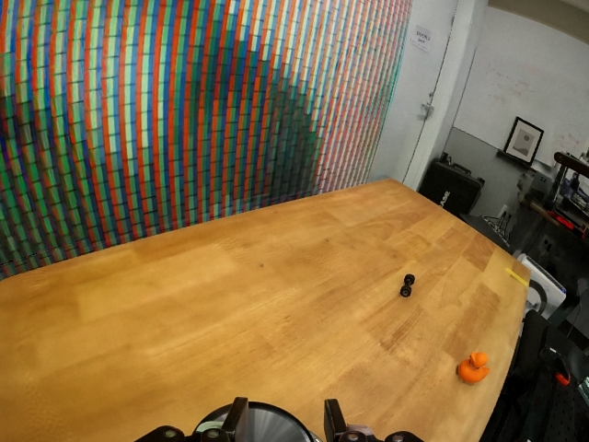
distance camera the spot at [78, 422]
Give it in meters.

roughly 0.171 m

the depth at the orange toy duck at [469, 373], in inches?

roughly 11.8 in

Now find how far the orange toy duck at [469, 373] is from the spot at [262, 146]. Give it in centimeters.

roughly 76.5 cm

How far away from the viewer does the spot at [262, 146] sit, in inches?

roughly 31.6 in

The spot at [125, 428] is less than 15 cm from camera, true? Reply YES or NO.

NO

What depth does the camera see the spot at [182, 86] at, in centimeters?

roughly 54.9 cm

